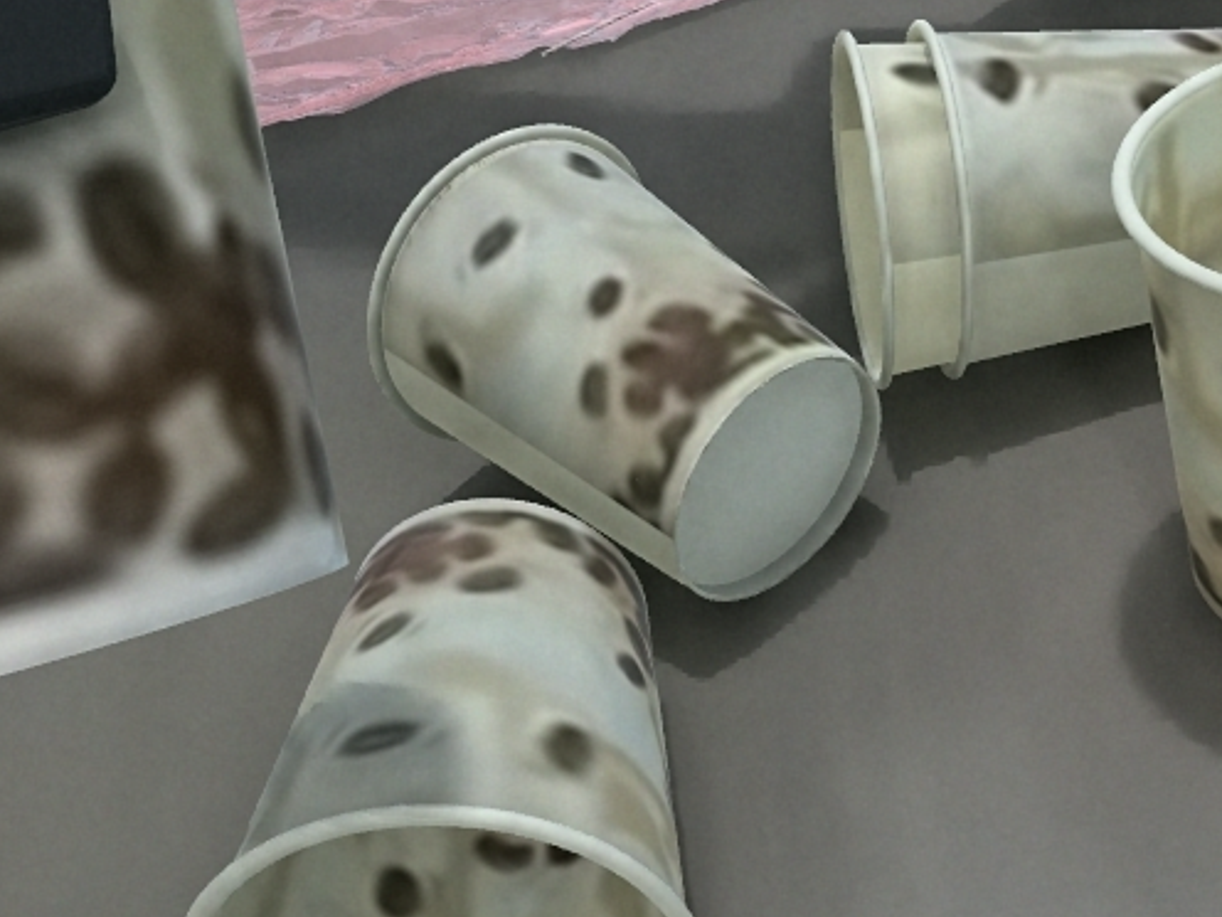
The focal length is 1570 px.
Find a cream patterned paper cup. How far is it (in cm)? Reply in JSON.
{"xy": [555, 250], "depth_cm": 31.6}
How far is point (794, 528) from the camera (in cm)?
33.8
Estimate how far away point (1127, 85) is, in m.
0.325
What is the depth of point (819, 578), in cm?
33.5
